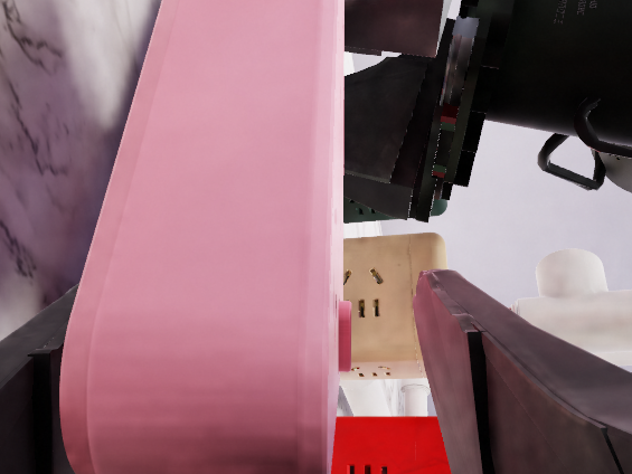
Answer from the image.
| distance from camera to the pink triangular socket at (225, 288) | 8.1 centimeters |
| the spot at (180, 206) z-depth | 8.8 centimeters |
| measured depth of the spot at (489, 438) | 11.3 centimeters |
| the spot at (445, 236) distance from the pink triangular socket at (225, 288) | 70.8 centimeters |
